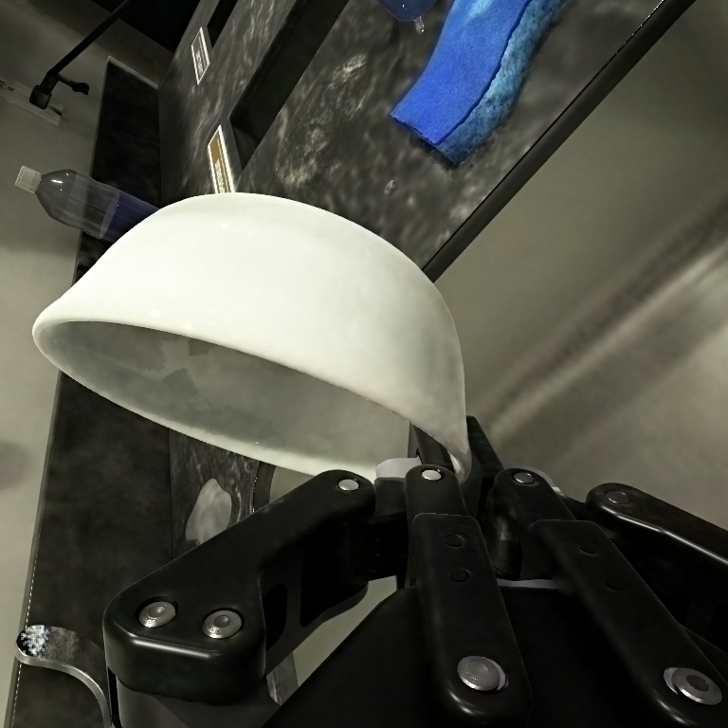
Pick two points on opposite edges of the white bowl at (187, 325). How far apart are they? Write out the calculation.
Real span: about 8.6 cm
Opposite edges: (90, 268), (464, 392)
Span in the image = sqrt((464 - 90)^2 + (392 - 268)^2) = 394 px
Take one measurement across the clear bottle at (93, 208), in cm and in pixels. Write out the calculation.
Real span: about 5.6 cm
Opposite edges: (83, 231), (104, 184)
Span in the image = sqrt((104 - 83)^2 + (231 - 184)^2) = 51 px
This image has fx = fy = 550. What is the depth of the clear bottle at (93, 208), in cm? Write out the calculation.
Distance = focal length * real span / span in the image = 550 * 5.6 / 51 = 60.4 cm
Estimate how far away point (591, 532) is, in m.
0.098
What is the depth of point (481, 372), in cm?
38.5
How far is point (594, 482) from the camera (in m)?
0.347
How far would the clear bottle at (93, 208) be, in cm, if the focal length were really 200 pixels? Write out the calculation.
Distance = focal length * real span / span in the image = 200 * 5.6 / 51 = 22.0 cm
